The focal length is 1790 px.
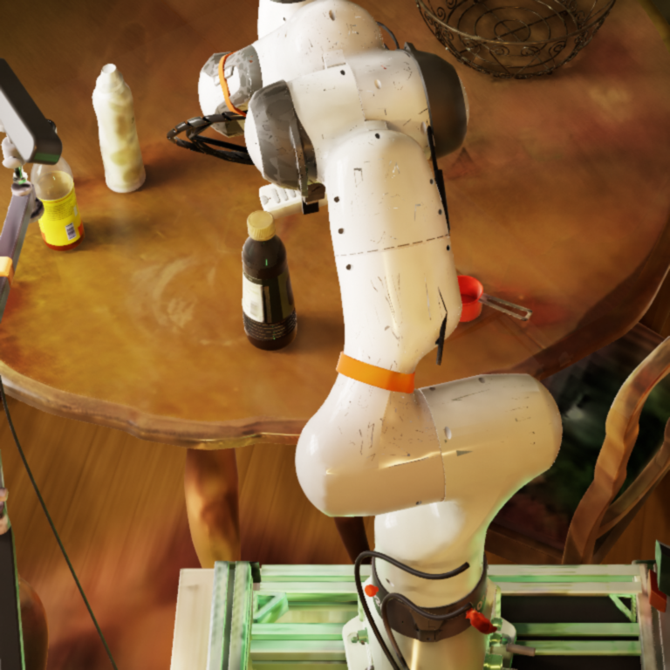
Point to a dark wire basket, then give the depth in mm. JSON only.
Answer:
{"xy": [542, 72], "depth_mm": 2593}

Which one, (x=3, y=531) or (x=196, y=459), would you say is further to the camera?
(x=196, y=459)

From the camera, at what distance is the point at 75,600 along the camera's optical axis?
295.3cm

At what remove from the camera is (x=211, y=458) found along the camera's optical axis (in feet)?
7.51

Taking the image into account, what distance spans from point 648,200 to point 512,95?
11.03 inches

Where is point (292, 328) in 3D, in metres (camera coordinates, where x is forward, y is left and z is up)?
(2.278, 0.054, 0.008)

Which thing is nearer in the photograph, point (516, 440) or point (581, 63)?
point (516, 440)

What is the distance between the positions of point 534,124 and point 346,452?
1034 millimetres

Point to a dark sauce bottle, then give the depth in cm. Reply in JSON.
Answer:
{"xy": [264, 299], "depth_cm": 221.5}

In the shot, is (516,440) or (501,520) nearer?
(516,440)

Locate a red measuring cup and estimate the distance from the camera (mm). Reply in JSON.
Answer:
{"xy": [473, 305], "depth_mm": 2289}

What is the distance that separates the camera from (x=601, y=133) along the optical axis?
2536 mm

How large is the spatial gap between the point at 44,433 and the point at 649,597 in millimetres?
1507

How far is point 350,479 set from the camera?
1.64m

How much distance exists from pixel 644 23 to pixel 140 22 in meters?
0.76

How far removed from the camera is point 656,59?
2635 mm

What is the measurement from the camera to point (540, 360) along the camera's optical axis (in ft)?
7.43

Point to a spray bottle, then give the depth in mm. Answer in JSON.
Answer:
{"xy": [109, 113], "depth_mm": 2378}

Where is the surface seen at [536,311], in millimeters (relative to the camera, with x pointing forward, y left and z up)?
(2320, -261, 31)

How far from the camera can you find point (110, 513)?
10.060 ft

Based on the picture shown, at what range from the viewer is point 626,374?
258.7cm
